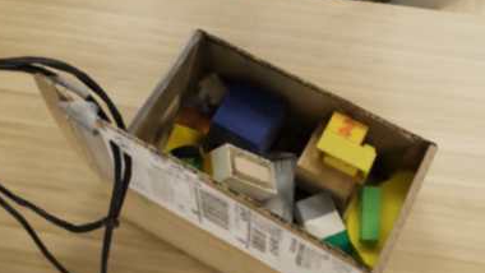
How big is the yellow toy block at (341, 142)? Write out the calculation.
Actual size ~ 4.8 cm
Edges: (323, 133), (374, 159)
Apparent size = sqrt((374 - 323)**2 + (159 - 133)**2) = 57 px
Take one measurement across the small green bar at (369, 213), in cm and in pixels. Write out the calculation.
Actual size ~ 4.9 cm
Edges: (368, 243), (371, 186)
Apparent size = sqrt((371 - 368)**2 + (243 - 186)**2) = 57 px
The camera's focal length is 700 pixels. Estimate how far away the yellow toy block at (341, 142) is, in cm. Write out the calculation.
Depth = focal length * actual size / apparent size = 700 * 4.8 / 57 = 58.9 cm
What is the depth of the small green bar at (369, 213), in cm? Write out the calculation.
Depth = focal length * actual size / apparent size = 700 * 4.9 / 57 = 60.2 cm
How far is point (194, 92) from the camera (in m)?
0.67
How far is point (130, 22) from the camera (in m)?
0.75
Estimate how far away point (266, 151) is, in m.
0.66
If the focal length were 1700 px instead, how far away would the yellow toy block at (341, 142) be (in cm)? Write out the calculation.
Depth = focal length * actual size / apparent size = 1700 * 4.8 / 57 = 143.2 cm
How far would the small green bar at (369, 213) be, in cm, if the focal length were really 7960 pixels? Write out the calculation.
Depth = focal length * actual size / apparent size = 7960 * 4.9 / 57 = 684.3 cm
